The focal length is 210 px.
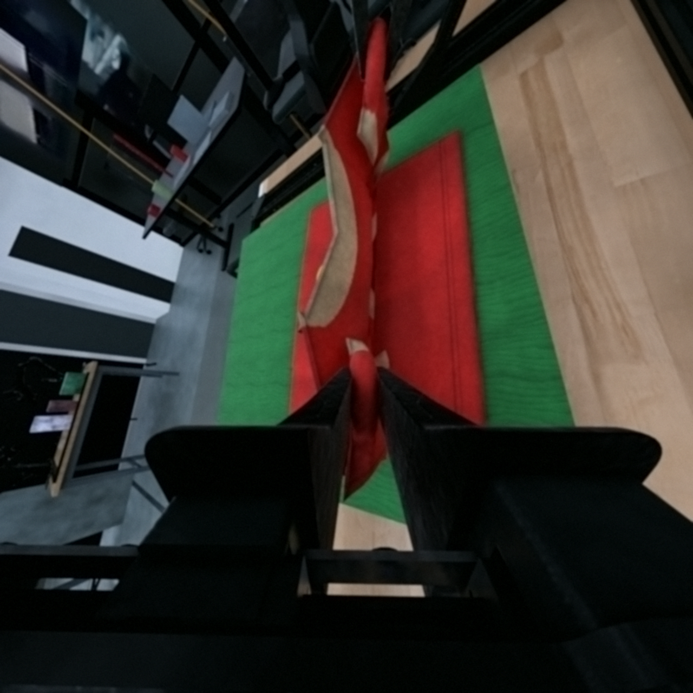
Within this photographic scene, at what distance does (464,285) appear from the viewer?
0.174 m

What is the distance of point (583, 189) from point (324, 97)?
0.440 metres

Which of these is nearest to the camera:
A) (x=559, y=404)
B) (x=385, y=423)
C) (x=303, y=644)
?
(x=303, y=644)

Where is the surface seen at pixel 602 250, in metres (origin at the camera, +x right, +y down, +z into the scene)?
(0.261, -0.097, 0.209)

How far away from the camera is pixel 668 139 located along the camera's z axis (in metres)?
0.199

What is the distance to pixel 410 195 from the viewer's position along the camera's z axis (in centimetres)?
22.3

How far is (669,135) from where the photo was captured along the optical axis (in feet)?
0.654

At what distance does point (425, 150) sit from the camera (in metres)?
0.224

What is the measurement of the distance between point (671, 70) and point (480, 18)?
291 mm

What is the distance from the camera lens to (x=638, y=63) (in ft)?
0.732

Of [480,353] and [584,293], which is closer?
[480,353]

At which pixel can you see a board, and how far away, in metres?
[516, 335], 0.151 metres

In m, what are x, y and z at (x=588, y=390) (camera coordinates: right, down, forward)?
(0.230, 0.041, 0.195)

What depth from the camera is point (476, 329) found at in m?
0.163

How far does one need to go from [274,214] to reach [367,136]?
54.6 centimetres

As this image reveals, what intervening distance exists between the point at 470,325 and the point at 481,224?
9.3 centimetres

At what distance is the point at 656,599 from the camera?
0.021 meters

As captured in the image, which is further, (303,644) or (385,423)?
(385,423)
